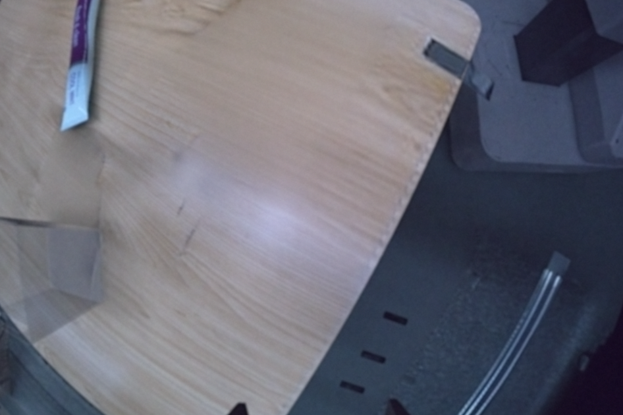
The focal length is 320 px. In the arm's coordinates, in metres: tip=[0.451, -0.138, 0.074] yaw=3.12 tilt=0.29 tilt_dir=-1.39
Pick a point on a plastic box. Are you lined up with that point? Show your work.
Plastic box: pixel (45, 255)
Where the gripper would land: (329, 301)
Error right in the image: about -0.225 m
Error up in the image: about 0.037 m
Image right, in the arm's axes = (cos(yaw), sin(yaw)) = (cos(3.12), sin(3.12)) = (-1.000, 0.022)
Image up, in the arm's axes = (-sin(yaw), cos(yaw)) = (-0.022, -1.000)
Move = error right * image right + error up * image up = -0.225 * (-1.000, 0.022) + 0.037 * (-0.022, -1.000) = (0.224, -0.042) m
Target = tip + move = (0.451, -0.138) + (0.224, -0.042) = (0.675, -0.180) m
Distance to move = sqrt(0.224^2 + (-0.042)^2) = 0.228 m
Lined up (within 0.02 m)? 0.228 >= 0.02, so no
